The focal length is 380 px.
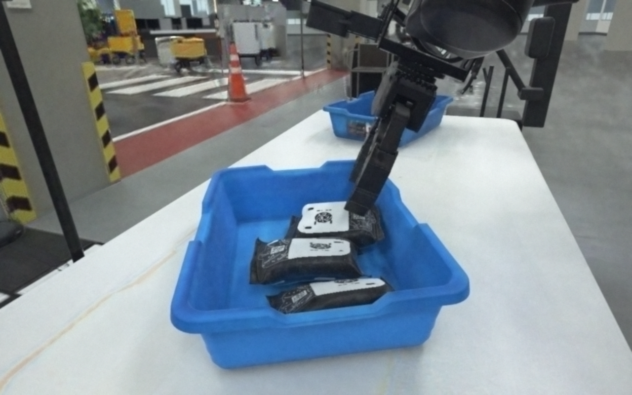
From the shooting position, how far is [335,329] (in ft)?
1.019

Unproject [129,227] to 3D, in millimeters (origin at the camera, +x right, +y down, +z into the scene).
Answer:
(-1037, 168, 2128)

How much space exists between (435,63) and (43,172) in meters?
1.599

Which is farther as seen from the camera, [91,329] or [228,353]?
[91,329]

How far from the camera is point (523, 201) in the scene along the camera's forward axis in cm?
62.4

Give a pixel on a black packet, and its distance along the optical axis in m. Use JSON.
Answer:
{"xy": [308, 258], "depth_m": 0.388}

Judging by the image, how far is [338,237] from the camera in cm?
45.5

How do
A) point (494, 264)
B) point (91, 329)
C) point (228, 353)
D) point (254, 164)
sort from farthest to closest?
point (254, 164) → point (494, 264) → point (91, 329) → point (228, 353)

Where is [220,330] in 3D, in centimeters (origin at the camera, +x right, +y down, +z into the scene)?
(-6.8, 9.5, 27.3)

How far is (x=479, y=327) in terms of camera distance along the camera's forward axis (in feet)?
1.212

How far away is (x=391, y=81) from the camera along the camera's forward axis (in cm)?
38.2

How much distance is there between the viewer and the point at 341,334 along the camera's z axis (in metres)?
0.316

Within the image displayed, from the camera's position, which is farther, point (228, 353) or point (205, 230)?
point (205, 230)

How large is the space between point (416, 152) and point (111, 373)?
0.713 meters

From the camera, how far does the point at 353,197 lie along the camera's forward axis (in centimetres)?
41.4

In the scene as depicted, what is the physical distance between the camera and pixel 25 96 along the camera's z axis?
1.362m

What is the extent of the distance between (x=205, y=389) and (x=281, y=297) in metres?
0.102

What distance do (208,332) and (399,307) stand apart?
0.140 meters
